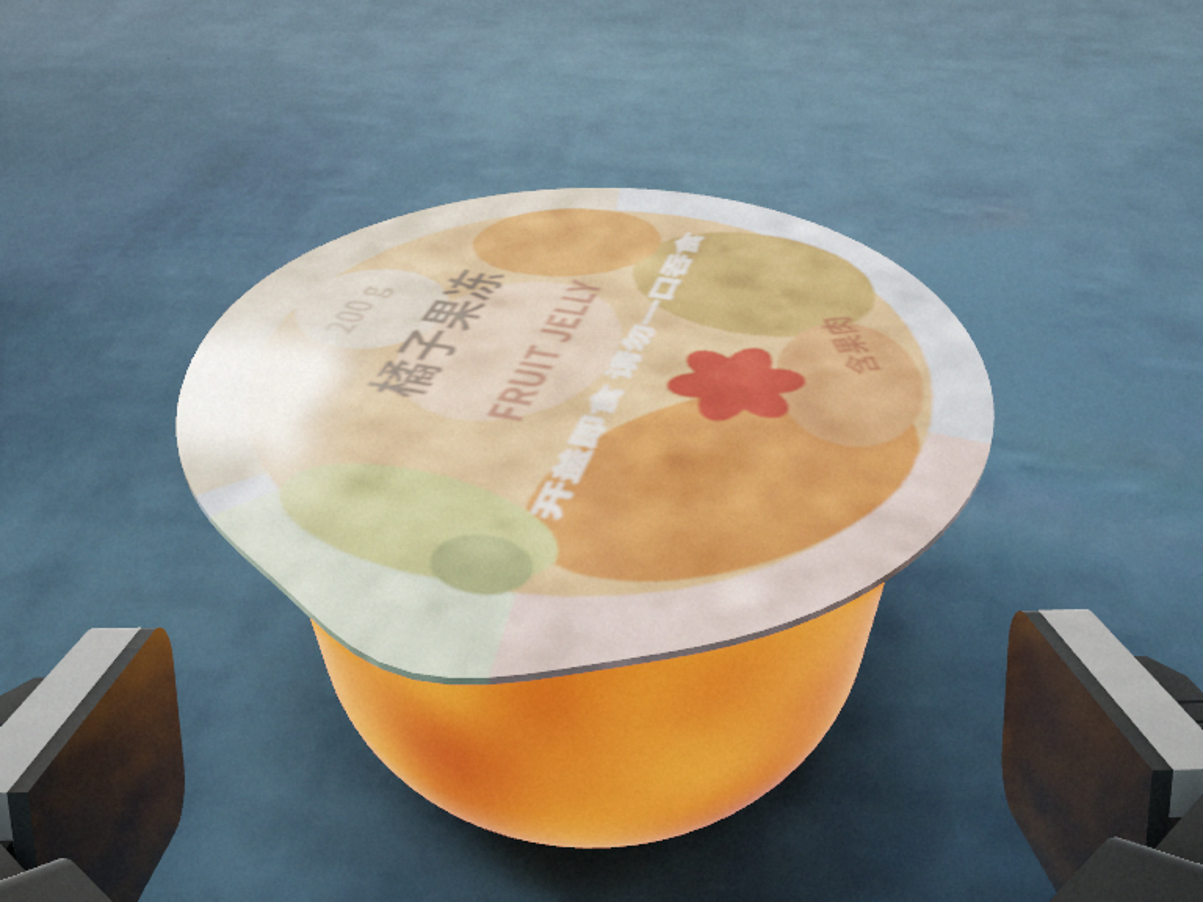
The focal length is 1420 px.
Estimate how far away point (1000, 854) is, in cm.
17.4
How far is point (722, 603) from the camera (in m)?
0.129
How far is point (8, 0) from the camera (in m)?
0.420
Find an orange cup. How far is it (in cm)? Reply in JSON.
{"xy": [563, 609], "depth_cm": 12.9}
